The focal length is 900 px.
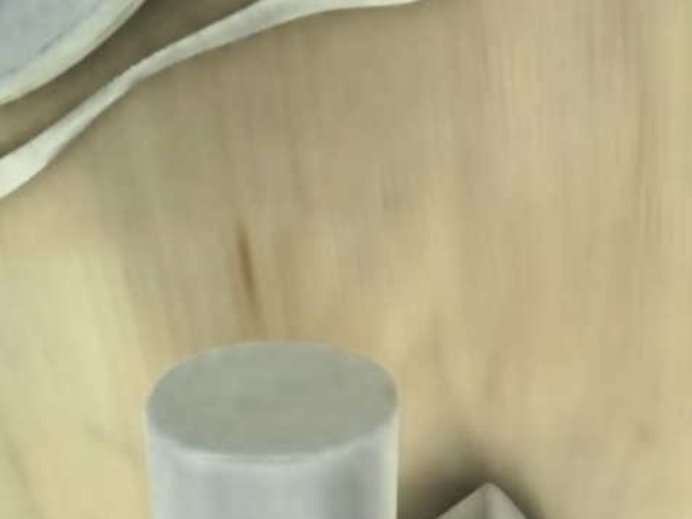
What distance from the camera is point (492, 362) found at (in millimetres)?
209

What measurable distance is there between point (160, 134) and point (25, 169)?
2.9 centimetres

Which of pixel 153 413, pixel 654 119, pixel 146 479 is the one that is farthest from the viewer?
pixel 146 479

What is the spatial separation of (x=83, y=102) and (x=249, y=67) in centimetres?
3.5

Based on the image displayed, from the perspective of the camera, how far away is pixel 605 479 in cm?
22.1

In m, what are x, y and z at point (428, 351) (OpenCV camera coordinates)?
(0.019, 0.021, 0.208)

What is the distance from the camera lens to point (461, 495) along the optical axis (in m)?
0.22

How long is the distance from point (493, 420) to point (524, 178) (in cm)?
6.0

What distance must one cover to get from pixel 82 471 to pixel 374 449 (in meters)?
0.13

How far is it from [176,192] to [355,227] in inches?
1.56

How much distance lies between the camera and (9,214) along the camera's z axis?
0.642ft

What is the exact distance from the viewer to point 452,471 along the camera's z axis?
219 mm

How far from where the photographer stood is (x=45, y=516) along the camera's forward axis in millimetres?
223

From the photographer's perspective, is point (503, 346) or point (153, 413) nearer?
point (153, 413)

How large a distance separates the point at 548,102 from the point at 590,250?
35 millimetres

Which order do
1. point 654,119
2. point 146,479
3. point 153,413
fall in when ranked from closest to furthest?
point 153,413 < point 654,119 < point 146,479

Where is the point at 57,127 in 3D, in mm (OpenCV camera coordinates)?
(-60, -27, 186)

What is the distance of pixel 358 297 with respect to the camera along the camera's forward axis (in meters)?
0.20

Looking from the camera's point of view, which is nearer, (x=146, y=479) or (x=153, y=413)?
(x=153, y=413)

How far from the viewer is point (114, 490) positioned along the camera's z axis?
220 mm

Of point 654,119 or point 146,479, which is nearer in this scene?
point 654,119

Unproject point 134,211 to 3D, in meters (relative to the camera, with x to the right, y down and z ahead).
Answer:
(-0.046, -0.010, 0.196)

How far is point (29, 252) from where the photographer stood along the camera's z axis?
19.9cm
